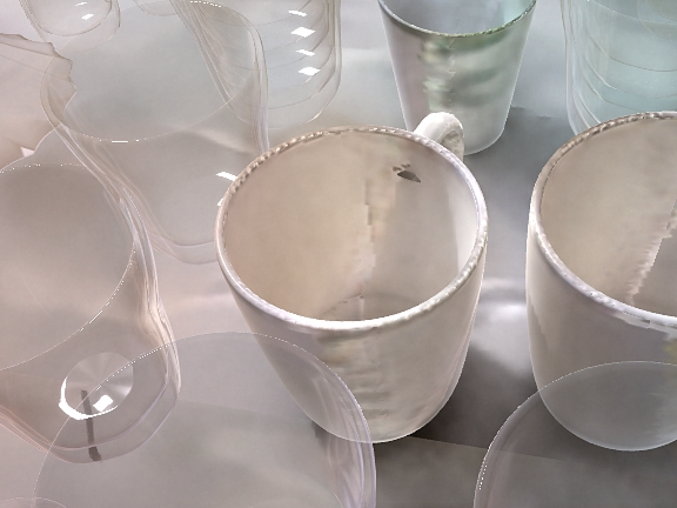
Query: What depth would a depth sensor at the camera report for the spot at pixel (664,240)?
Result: 273 mm
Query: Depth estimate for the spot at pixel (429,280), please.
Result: 298 mm
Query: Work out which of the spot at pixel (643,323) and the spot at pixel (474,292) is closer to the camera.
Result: the spot at pixel (643,323)
